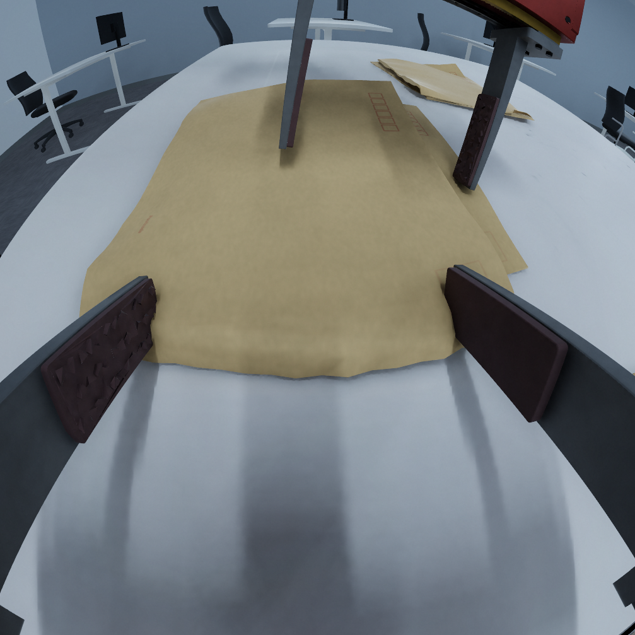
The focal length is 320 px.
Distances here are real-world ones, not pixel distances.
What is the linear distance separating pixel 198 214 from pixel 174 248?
21mm

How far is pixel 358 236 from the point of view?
119 millimetres

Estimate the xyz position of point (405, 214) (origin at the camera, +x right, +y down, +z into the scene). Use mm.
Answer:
(37, -44, 129)

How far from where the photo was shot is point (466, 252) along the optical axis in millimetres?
114

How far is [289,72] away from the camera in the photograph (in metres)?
0.11

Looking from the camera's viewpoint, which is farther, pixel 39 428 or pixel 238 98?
pixel 238 98

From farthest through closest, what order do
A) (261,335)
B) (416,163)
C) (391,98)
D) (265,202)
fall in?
1. (391,98)
2. (416,163)
3. (265,202)
4. (261,335)

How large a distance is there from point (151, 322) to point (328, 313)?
5.5 centimetres

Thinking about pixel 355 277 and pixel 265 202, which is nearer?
pixel 355 277

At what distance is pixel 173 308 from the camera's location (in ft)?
0.31

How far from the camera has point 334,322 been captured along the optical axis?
93mm

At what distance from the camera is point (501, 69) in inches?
4.41

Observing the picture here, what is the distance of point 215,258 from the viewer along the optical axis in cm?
11.0

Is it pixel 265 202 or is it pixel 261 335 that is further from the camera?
pixel 265 202

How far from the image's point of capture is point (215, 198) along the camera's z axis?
0.13m

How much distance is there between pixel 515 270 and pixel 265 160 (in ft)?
0.44

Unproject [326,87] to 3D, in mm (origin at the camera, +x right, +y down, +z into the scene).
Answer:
(7, -176, 202)

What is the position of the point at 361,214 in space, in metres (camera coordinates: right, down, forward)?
(0.018, -0.043, 0.128)

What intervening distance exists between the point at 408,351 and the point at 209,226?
0.290ft

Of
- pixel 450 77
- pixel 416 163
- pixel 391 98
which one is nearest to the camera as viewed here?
pixel 416 163

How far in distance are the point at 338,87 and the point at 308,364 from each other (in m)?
0.22

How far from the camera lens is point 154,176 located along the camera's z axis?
0.493ft

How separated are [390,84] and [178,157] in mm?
176
